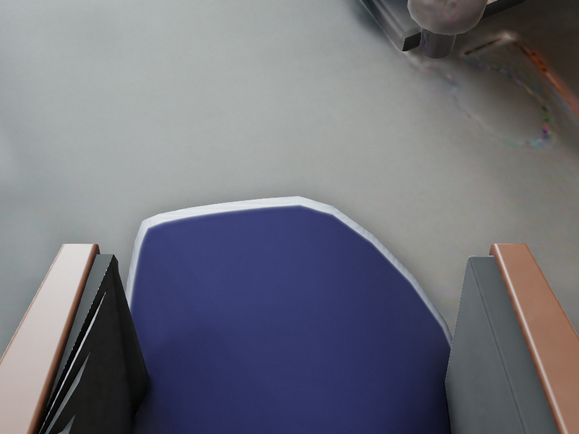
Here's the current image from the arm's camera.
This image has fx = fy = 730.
<question>Find the distance between point [513, 92] and the camera. I need it in cm. No need to be exact. Reply in plain English.</question>
<answer>16 cm.</answer>
<question>So how far away from us is point [330, 214] in this picture, in cm? No need to be exact. Reply in plain English.</question>
<answer>It's about 12 cm away.</answer>
<question>State how much farther from the camera point [339, 96] is than point [155, 243]. I need it in cm. No need to be exact. Reply in plain English.</question>
<answer>Roughly 4 cm.</answer>
